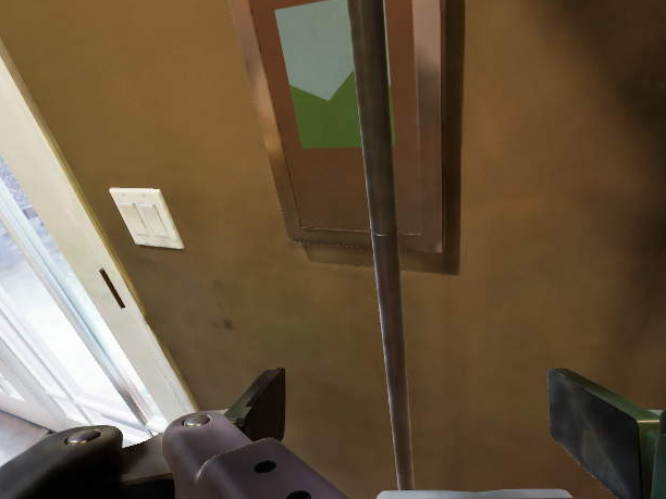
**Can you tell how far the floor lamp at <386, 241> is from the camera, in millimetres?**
Approx. 220 mm.

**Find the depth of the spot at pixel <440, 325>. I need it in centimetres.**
Approx. 51.0 cm.

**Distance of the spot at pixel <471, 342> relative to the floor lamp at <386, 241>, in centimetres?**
Approx. 35.9 cm.

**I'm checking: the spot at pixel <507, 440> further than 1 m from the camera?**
Nope.

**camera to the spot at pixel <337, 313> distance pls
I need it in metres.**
Approx. 0.583 m.

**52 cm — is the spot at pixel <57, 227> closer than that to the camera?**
Nope.

